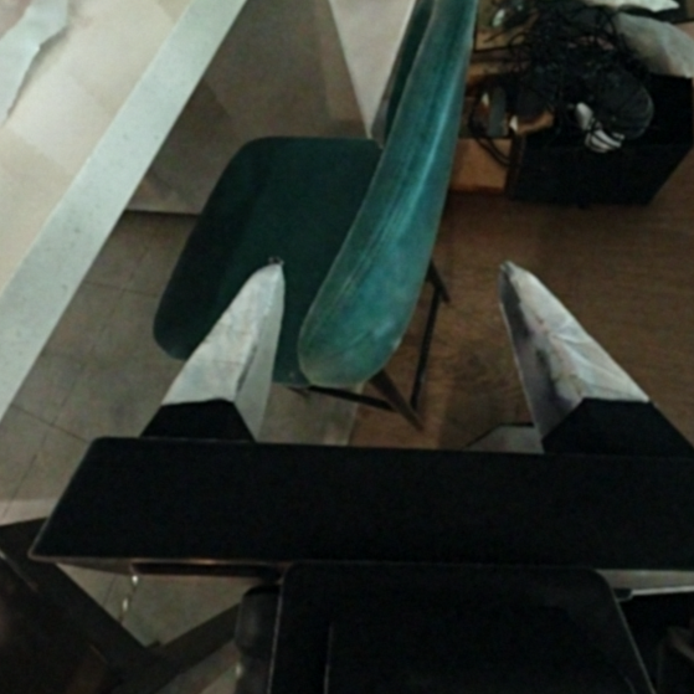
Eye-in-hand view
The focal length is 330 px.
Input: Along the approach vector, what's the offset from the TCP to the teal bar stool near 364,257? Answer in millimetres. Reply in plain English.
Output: Looking down the gripper's axis, the fingertips are behind the teal bar stool near 364,257 by 50 mm.
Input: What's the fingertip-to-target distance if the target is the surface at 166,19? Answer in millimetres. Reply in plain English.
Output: The distance separating the surface at 166,19 from the fingertips is 383 mm.
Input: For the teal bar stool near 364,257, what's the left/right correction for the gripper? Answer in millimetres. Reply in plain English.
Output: Measured sideways from the fingers, the position of the teal bar stool near 364,257 is 5 mm left.
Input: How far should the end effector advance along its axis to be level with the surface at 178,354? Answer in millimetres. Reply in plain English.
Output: Ignoring sideways offset, the surface at 178,354 is ahead of the fingertips along the gripper's pointing direction by 177 mm.
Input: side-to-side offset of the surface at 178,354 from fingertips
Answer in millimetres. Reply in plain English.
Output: Measured sideways from the fingers, the position of the surface at 178,354 is 263 mm left.
